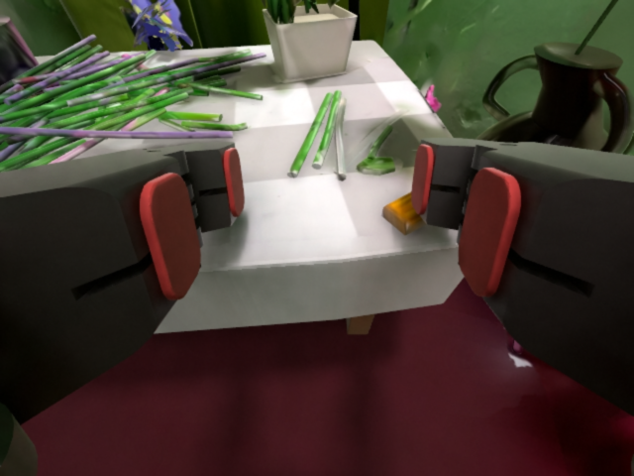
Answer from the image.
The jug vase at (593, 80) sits 273 mm from the camera.
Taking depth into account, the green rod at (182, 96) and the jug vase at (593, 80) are 409 mm apart.
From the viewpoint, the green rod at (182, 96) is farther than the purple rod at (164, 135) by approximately 36 mm.
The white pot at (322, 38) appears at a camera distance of 302 mm.
